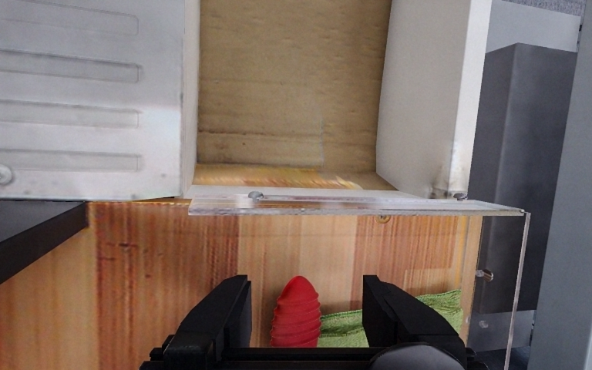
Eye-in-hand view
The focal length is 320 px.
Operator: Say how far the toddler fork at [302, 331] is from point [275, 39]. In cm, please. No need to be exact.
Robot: around 20 cm
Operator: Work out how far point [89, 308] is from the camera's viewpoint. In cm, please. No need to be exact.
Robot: around 14 cm
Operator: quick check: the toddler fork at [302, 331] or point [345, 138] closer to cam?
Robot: the toddler fork at [302, 331]
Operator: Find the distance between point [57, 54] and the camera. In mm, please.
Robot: around 122 mm
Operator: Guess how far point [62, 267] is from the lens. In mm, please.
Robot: around 132 mm
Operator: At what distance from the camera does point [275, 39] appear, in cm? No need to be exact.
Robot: around 24 cm
